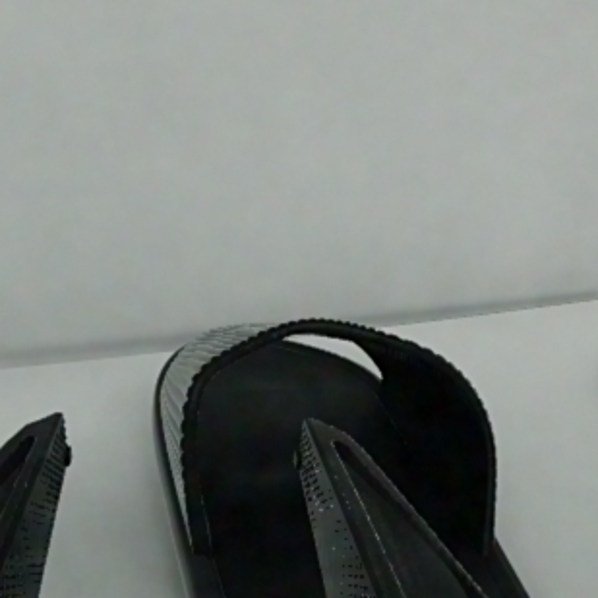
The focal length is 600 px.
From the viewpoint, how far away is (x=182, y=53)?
25.7cm

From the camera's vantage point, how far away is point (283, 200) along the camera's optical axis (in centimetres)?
30.2

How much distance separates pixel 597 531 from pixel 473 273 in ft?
0.689

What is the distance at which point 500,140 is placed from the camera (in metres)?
0.348

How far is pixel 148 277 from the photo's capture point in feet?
0.935

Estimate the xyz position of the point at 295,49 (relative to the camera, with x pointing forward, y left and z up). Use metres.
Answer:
(0.279, -0.002, 0.123)

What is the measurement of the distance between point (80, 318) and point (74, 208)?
0.055 meters

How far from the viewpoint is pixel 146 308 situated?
29.0 cm

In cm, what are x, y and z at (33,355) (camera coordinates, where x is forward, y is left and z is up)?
(27.2, 13.0, -2.8)

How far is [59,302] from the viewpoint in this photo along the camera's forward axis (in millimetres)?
270

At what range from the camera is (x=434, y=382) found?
7.28 inches

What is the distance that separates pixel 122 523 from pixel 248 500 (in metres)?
0.042

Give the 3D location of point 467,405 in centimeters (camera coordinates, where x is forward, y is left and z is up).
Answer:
(17.0, -5.0, -3.1)

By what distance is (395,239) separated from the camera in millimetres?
338

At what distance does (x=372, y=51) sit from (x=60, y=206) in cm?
17.8

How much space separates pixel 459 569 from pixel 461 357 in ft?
0.860

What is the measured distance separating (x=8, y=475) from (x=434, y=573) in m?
0.064

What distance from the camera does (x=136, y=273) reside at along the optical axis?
28.2 centimetres
